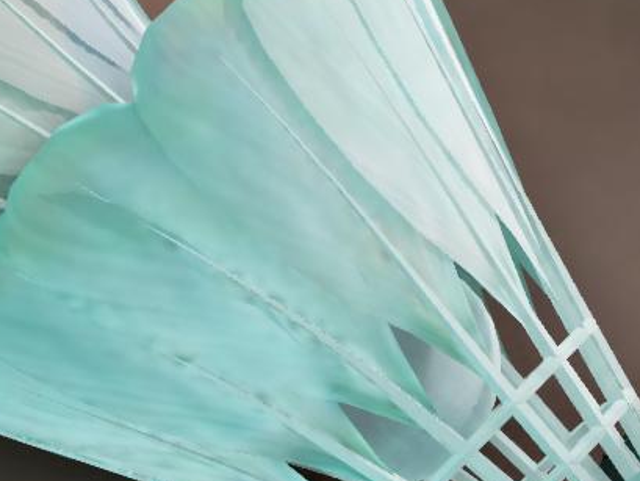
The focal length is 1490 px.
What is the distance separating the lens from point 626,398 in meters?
0.134

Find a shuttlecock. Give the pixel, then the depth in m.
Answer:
(138, 334), 0.123 m

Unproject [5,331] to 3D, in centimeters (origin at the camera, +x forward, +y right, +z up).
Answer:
(12.4, -2.6, -0.8)

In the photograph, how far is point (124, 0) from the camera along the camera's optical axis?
5.66 inches

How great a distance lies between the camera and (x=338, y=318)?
124mm

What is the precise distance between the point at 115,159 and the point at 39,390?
2.4cm

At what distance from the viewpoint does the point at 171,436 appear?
13.0cm

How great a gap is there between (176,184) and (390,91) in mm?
20

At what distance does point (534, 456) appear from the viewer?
16.1cm

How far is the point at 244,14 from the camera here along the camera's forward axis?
0.121 m

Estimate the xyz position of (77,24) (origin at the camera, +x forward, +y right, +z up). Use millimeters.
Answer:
(133, -22, 20)

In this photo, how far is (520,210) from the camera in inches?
5.33

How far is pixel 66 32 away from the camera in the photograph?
13.3 cm
